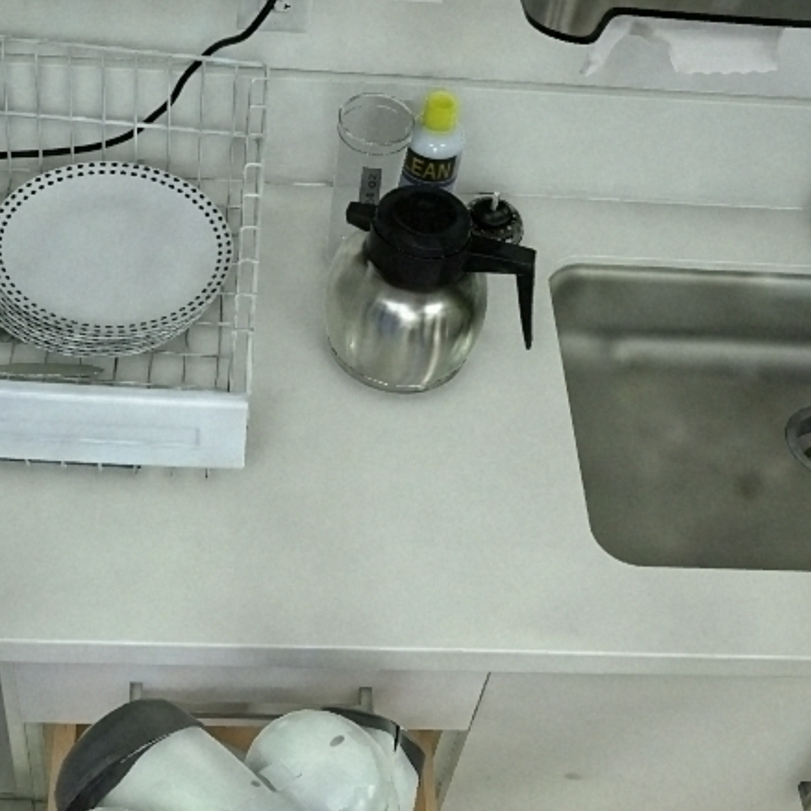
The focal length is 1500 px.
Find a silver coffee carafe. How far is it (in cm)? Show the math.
Location: (389, 321)
Edge pixels: (326, 287), (533, 327)
Size in pixels = sqrt((533 - 326)^2 + (327 - 287)^2) = 211 px
Physical size ≈ 21.4 cm
Distance from the camera = focal length * physical size / size in pixels = 1500 * 21.4 / 211 = 152.1 cm
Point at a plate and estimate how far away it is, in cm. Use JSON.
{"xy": [128, 250], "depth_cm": 159.2}
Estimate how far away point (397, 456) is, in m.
1.504
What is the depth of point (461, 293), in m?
1.477
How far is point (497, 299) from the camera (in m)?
1.649
